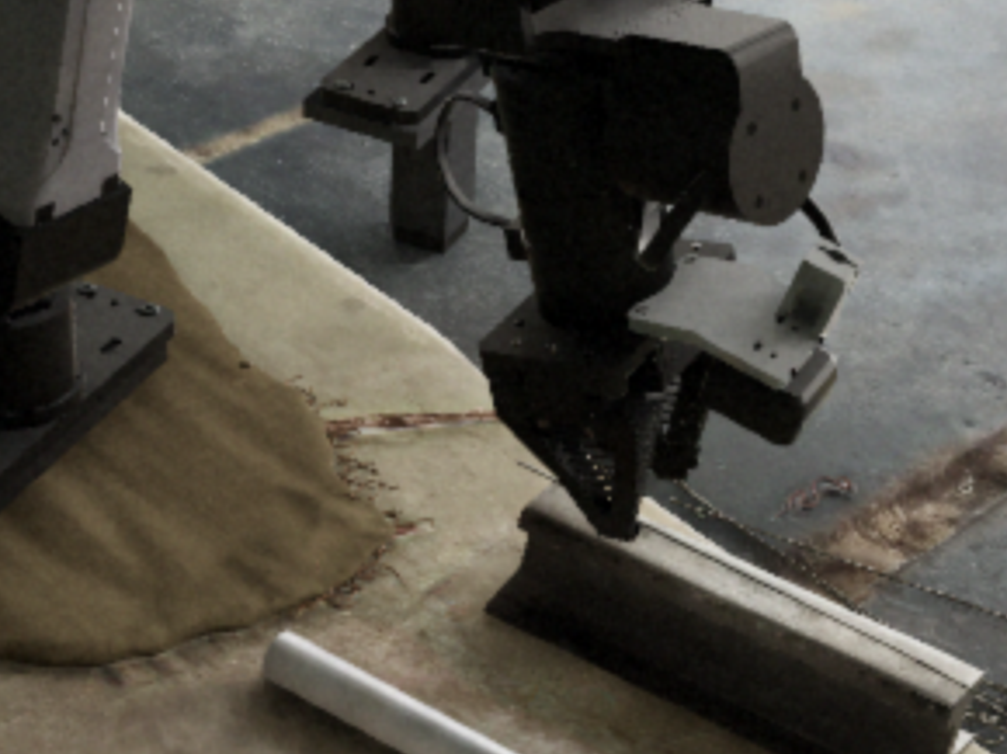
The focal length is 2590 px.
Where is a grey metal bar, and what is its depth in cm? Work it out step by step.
Position in the image: (859, 703)
Opposite edges: (526, 542), (963, 753)
Apparent span = sqrt((963 - 526)^2 + (753 - 542)^2) = 485 px
True span ≈ 24.0 cm
Distance from the camera = focal length * true span / apparent span = 2590 * 24.0 / 485 = 128.2 cm
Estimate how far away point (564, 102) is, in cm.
95.6
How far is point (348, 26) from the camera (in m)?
2.001
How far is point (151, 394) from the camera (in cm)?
136.8
